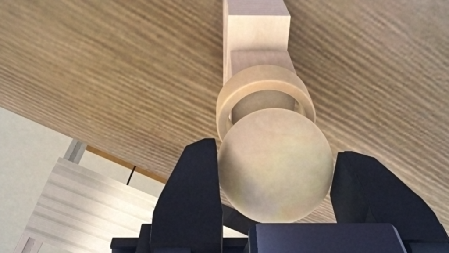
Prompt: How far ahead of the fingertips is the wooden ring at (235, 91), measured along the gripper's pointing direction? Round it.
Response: 1 in

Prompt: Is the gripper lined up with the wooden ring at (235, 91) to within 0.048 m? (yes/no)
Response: yes

